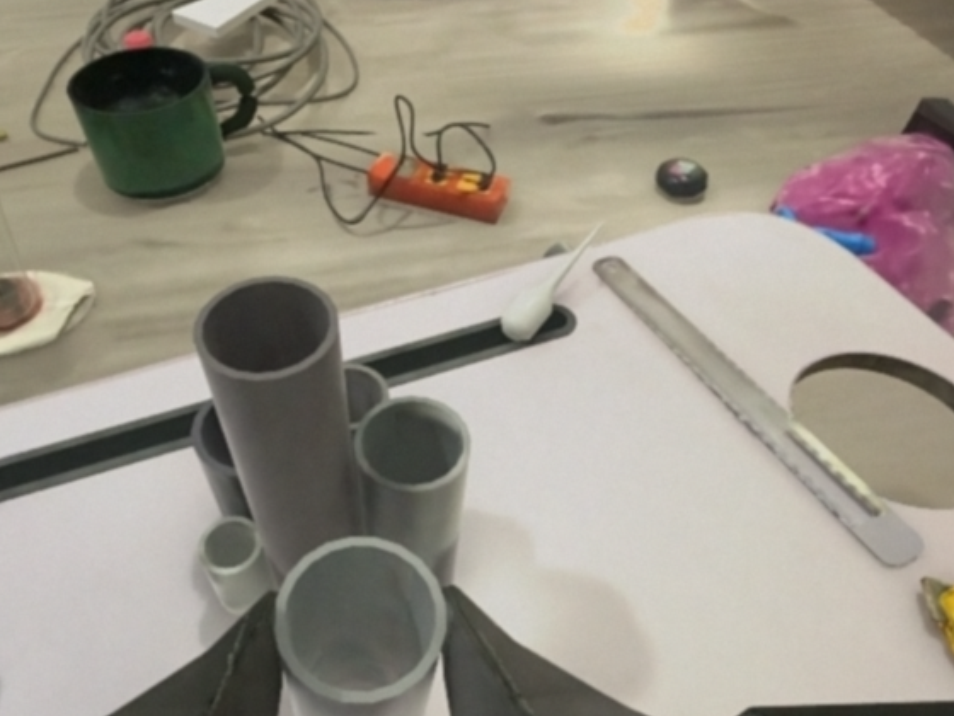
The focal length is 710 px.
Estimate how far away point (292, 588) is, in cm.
13.8
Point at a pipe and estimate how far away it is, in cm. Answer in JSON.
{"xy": [379, 612], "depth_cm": 16.9}
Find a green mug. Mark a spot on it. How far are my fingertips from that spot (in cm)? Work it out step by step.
Where the fingertips would meet: at (360, 582), depth ~ 14.4 cm
Green mug: at (179, 137), depth ~ 78.9 cm
Forward = object depth - fingertip depth = 78.9 - 14.4 = 64.5 cm
Right of the fingertips ~ -22.6 cm
Down from the fingertips ~ -33.5 cm
Total distance = sqrt(forward**2 + right**2 + down**2) = sqrt(64.5**2 + (-22.6)**2 + (-33.5)**2) = 76.1 cm
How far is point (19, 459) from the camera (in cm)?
30.3
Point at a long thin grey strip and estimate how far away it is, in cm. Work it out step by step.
Location: (816, 473)
Edges: (607, 255), (910, 558)
Apparent span = sqrt((910 - 607)**2 + (558 - 255)**2) = 429 px
True span ~ 19.0 cm
Depth = focal length * true span / apparent span = 710 * 19.0 / 429 = 31.4 cm
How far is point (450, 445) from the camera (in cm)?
21.5
